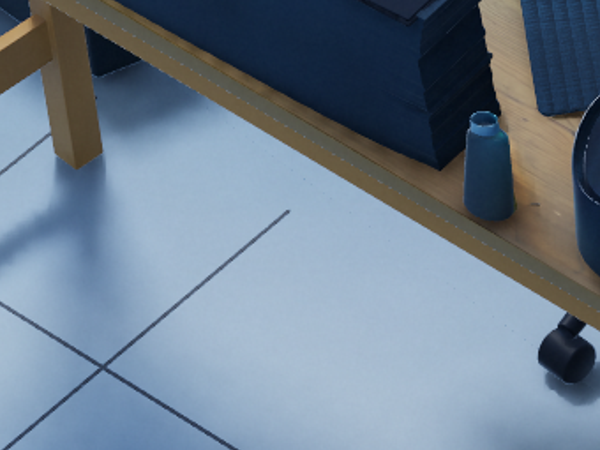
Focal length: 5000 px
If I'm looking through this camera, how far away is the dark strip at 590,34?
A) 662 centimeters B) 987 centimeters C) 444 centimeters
C)
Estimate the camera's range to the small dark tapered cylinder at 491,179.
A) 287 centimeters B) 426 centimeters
B)
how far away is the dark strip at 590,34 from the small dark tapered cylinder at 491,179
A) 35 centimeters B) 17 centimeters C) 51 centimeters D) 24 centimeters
D)
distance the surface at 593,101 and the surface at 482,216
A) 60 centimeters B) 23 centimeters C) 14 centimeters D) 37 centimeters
C)
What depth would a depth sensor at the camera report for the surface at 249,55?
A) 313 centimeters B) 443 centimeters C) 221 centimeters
B)
